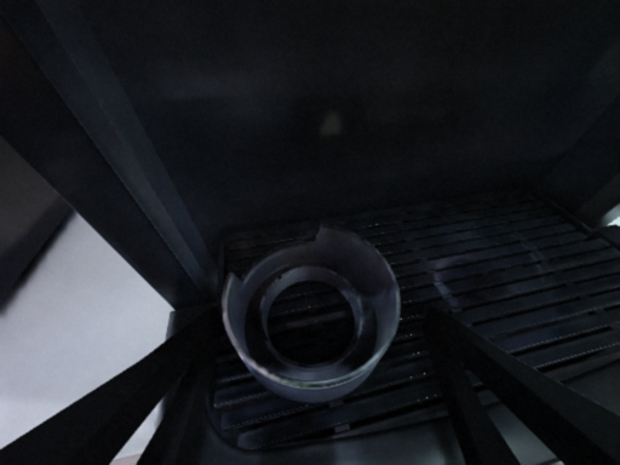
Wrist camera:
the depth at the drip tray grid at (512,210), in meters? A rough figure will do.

Around 0.18 m.

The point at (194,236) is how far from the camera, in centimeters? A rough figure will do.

Around 15 cm.

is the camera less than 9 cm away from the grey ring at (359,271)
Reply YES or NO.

NO.

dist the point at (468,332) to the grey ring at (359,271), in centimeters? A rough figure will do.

Around 6 cm.

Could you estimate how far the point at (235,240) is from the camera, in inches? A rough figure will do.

Around 6 in.

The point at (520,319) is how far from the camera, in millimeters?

Around 124 mm.

